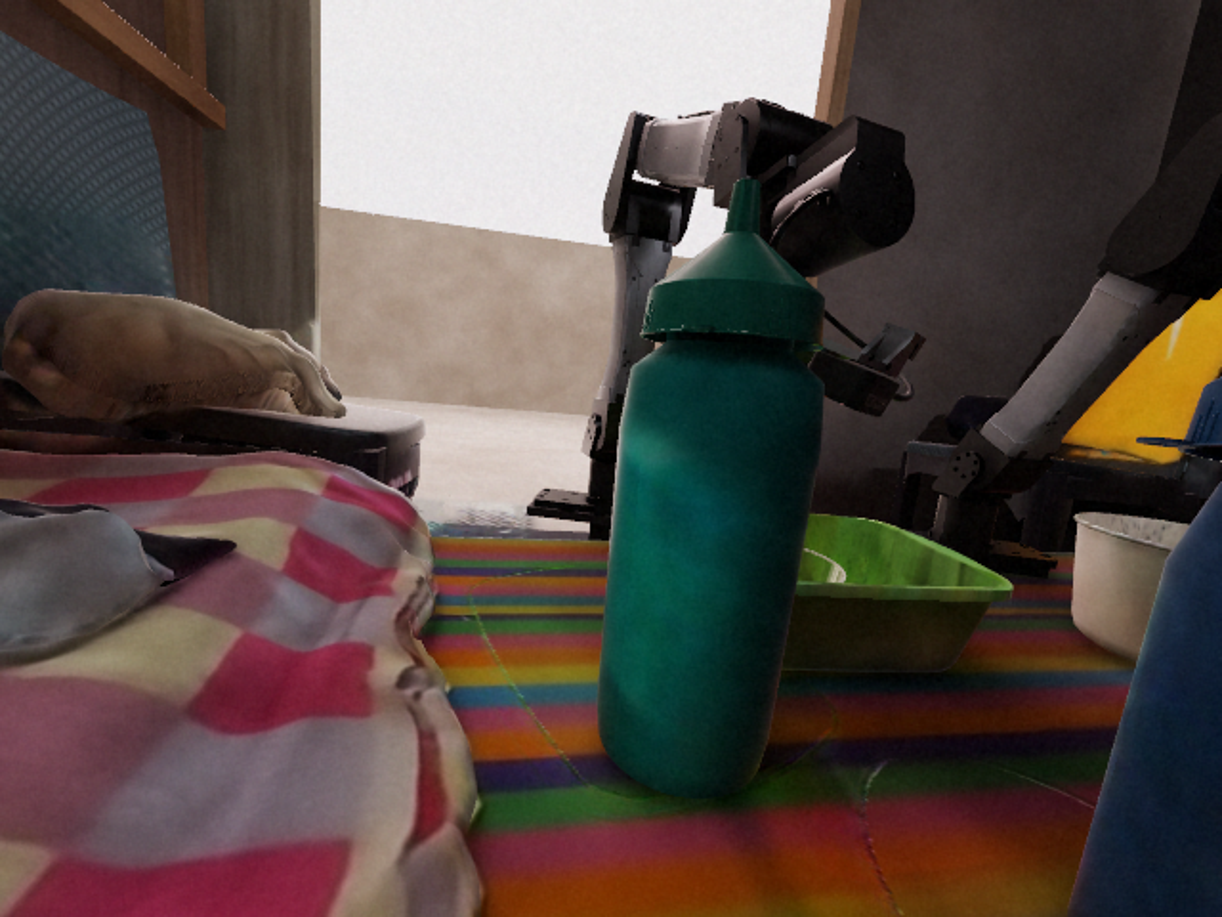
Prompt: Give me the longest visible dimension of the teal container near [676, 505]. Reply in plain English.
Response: It measures roughly 20.8 cm.

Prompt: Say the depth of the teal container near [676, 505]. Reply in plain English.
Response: Roughly 21.0 cm.

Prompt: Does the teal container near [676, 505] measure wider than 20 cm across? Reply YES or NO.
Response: NO.

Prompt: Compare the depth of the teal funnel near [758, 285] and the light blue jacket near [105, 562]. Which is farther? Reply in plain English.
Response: The light blue jacket is further away.

